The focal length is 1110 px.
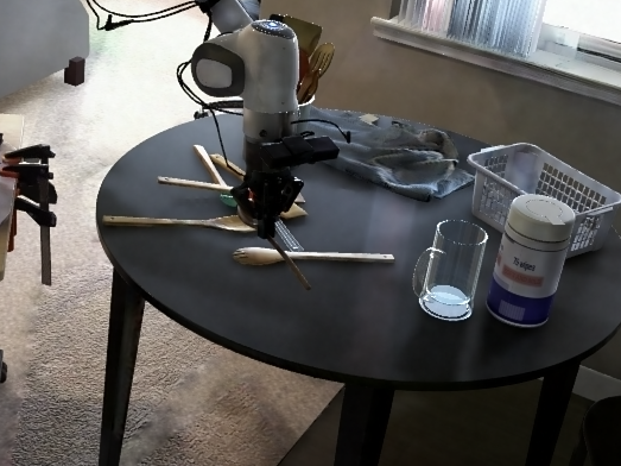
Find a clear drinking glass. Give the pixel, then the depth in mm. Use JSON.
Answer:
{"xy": [455, 275], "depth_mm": 1875}

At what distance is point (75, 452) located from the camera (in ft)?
8.514

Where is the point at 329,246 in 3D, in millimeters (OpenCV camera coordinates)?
(36, 26, 2086)

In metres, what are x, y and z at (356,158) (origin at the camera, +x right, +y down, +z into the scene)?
(0.100, -0.161, 2.405)

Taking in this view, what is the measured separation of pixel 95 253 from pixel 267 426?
2.976 ft

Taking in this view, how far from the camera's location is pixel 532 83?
2.792 meters

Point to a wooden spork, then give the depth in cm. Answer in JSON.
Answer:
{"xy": [388, 257], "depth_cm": 206.5}

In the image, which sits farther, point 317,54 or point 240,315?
point 317,54

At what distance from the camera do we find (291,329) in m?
1.832

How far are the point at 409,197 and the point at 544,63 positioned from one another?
68.6 cm

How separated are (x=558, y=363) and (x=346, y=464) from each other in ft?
1.291

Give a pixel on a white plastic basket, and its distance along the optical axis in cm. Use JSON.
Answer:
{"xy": [527, 155], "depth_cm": 233.1}

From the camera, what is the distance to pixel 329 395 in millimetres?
2913

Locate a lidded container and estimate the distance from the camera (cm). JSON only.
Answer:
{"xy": [532, 259], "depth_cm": 186.1}

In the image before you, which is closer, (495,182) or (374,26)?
(495,182)

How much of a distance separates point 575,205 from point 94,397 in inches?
49.90

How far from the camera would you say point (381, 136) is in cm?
249.0

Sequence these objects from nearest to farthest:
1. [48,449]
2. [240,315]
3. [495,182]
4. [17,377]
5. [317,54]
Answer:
[240,315] → [495,182] → [317,54] → [48,449] → [17,377]

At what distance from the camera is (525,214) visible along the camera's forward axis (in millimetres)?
1845

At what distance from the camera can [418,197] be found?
7.510ft

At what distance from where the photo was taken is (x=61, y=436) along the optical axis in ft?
8.643
